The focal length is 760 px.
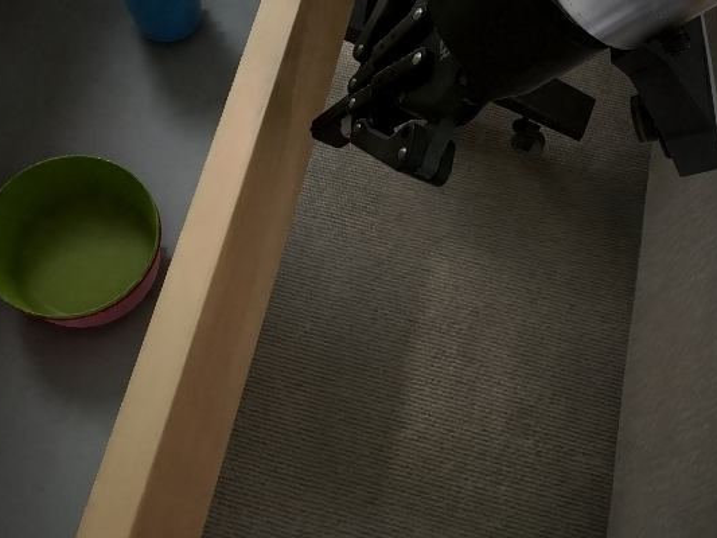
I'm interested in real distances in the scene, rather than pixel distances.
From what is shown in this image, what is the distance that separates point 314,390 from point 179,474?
70.0 cm

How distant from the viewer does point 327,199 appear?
1.18 m

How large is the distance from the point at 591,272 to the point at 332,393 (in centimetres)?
43.2

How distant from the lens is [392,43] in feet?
1.21

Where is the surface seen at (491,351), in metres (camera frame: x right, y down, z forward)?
(0.193, 0.120, 1.100)

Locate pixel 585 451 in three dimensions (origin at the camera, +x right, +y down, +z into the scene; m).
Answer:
(0.316, 0.253, 1.056)

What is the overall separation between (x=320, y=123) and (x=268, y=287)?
6.02 inches

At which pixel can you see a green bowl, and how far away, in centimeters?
(73, 264), 54.0 centimeters

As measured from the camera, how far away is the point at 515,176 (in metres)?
1.20

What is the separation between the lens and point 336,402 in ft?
3.49

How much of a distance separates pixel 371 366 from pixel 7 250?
637 mm

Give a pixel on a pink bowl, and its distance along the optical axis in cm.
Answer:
(149,279), 51.7 cm

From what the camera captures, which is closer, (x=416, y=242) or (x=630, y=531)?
(x=630, y=531)

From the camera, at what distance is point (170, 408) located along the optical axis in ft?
1.05

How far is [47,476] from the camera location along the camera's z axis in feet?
1.62

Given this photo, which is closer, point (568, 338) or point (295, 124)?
point (295, 124)

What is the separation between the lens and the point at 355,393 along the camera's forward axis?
3.512 feet

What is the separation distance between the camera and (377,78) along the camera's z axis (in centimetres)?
37.3

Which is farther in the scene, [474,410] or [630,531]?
[474,410]
